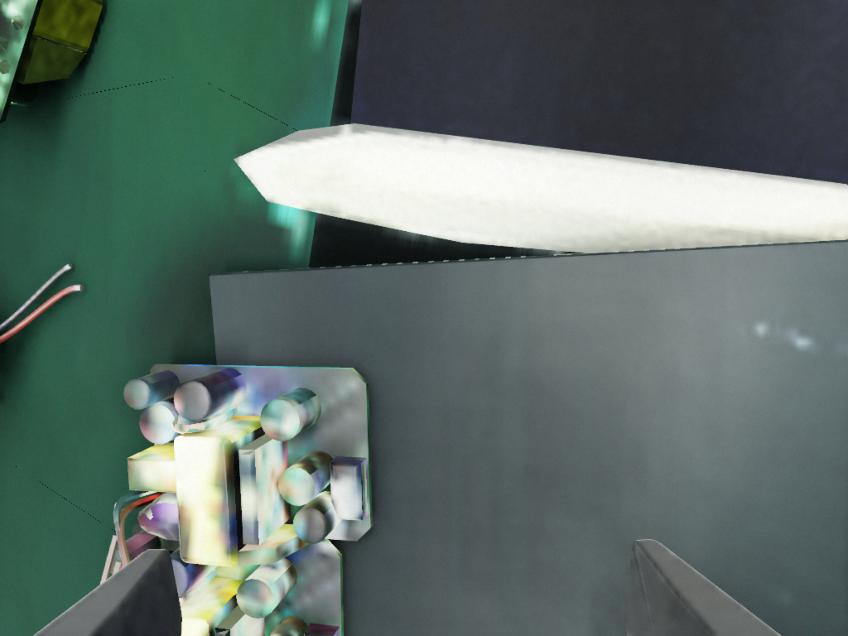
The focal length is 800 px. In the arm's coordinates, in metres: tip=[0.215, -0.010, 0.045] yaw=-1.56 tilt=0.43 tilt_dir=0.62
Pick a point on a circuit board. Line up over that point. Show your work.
Circuit board: pixel (283, 449)
Where the gripper would land: (471, 469)
Gap right in the image ≈ -0.038 m
Gap up in the image ≈ 0.003 m
Image right, in the arm's axes = (cos(yaw), sin(yaw)) = (cos(-1.56), sin(-1.56)) = (0.011, -1.000)
Image up, in the arm's axes = (-sin(yaw), cos(yaw)) = (1.000, 0.011)
Move = gap right * image right + gap up * image up = -0.038 * (0.011, -1.000) + 0.003 * (1.000, 0.011) = (0.003, 0.038) m
Goal = tip + move = (0.215, -0.010) + (0.003, 0.038) = (0.218, 0.028) m
Length of the move = sqrt(0.003^2 + 0.038^2) = 0.038 m
Lined up before the move (within 0.02 m)? 0.038 >= 0.02, so no
